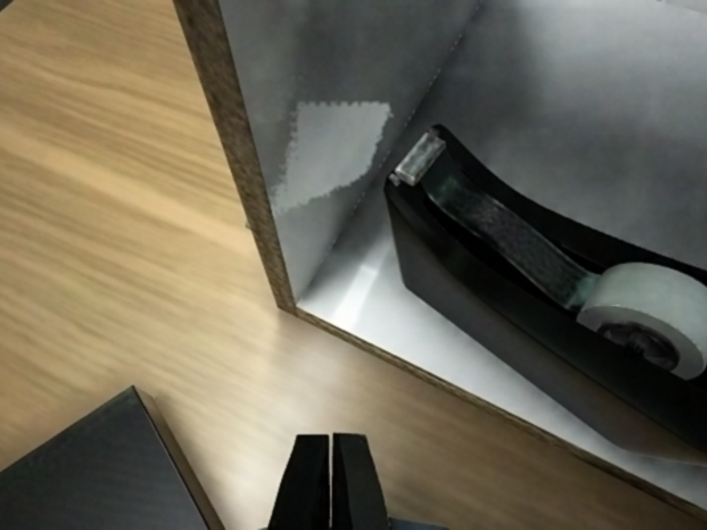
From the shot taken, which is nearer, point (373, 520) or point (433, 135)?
point (373, 520)

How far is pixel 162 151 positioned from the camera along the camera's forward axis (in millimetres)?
287

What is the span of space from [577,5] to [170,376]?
0.334 meters

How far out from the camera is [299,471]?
83 millimetres

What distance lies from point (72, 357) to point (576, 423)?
0.228 meters

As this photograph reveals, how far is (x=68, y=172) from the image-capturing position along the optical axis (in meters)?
0.279

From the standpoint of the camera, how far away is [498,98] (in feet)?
0.936

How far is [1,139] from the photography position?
0.954 feet

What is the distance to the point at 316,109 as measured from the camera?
0.154 meters

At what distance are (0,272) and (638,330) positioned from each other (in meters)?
0.291

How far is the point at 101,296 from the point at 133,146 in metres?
0.098

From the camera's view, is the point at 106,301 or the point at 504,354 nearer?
the point at 504,354

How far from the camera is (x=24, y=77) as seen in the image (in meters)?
0.315

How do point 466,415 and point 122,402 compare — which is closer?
point 122,402

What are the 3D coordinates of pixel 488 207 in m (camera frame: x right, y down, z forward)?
(0.052, -0.022, 0.190)

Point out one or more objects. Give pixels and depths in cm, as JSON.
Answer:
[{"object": "black tape dispenser", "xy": [613, 304], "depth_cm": 16.2}]

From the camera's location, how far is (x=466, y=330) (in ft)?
0.702

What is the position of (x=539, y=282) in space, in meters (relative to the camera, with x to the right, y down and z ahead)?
(0.068, 0.007, 0.182)
